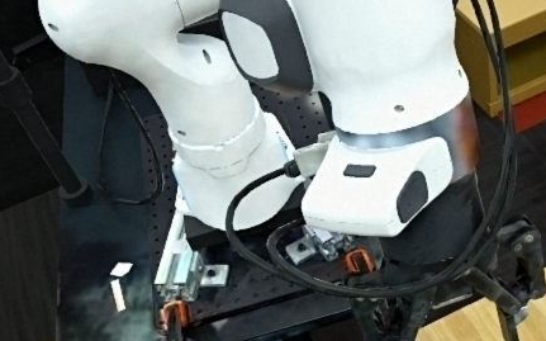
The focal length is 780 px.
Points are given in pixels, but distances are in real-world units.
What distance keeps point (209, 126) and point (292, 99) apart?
1.306ft

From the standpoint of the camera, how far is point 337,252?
1.04m

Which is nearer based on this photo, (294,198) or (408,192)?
(408,192)

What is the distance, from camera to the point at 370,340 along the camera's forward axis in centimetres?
54.5

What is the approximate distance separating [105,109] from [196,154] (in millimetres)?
470

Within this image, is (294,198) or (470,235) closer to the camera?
(470,235)

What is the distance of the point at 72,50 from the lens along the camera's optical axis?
820 mm

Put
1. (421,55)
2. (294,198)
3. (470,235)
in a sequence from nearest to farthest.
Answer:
(421,55) → (470,235) → (294,198)

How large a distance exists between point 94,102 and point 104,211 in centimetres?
28.9

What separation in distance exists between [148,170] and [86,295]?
23.7 cm

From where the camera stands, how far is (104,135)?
1.34 meters

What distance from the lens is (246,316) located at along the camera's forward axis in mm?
1027

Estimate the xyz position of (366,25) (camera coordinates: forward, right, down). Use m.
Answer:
(0.425, 0.051, -0.078)

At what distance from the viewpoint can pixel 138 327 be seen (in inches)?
41.59

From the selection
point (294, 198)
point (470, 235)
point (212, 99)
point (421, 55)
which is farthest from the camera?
point (294, 198)

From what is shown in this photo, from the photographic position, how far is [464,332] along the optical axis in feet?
3.08

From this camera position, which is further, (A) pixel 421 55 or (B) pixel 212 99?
(B) pixel 212 99

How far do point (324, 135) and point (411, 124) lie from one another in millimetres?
137

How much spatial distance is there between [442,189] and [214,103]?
1.596 ft

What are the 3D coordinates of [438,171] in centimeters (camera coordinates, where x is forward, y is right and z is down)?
(45.7, 9.9, 0.1)

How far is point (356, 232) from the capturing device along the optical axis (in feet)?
1.46

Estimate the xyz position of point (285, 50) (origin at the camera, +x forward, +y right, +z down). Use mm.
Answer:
(476, 8, -72)

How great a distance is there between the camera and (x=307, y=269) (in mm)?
1042
